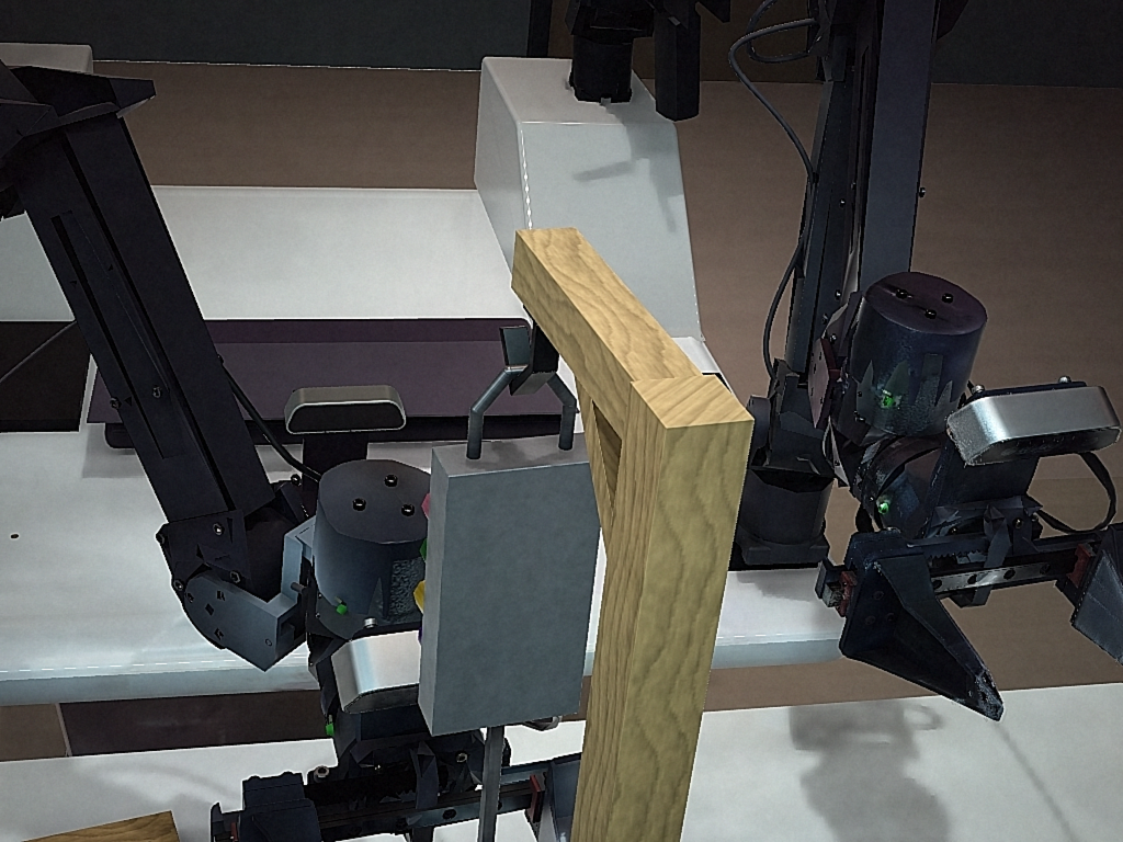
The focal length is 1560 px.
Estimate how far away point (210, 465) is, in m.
0.715
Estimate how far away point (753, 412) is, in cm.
101.4
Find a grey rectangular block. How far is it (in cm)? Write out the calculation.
Position in the image: (514, 633)
Edges: (423, 598), (591, 607)
Size in pixels = sqrt((591 - 423)**2 + (607 - 598)**2) = 168 px
Actual size ~ 5.5 cm
Depth = focal length * actual size / size in pixels = 1560 * 5.5 / 168 = 51.1 cm
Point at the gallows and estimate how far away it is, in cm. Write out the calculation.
Position in the image: (649, 625)
Edges: (612, 271), (686, 803)
Size in pixels = sqrt((686 - 612)**2 + (803 - 271)**2) = 537 px
Actual size ~ 14.0 cm
Depth = focal length * actual size / size in pixels = 1560 * 14.0 / 537 = 40.7 cm
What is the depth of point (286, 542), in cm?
70.2
